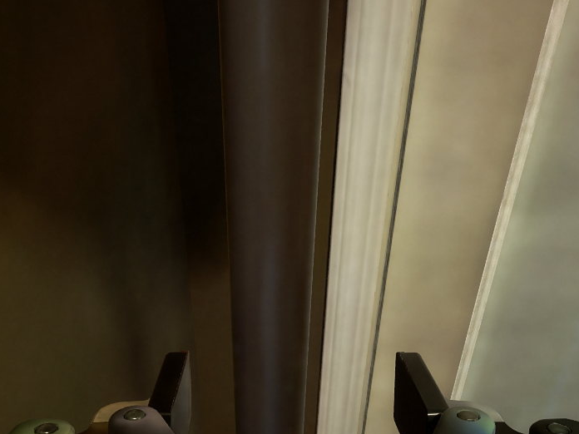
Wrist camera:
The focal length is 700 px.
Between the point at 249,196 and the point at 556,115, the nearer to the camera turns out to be the point at 249,196.
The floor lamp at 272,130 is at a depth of 140 mm.
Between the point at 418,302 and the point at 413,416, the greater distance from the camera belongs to the point at 418,302.
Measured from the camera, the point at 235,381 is 201 mm away.
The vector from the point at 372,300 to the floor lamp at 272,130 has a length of 718 mm.
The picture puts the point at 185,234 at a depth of 854 mm.
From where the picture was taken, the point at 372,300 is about 840 mm away.
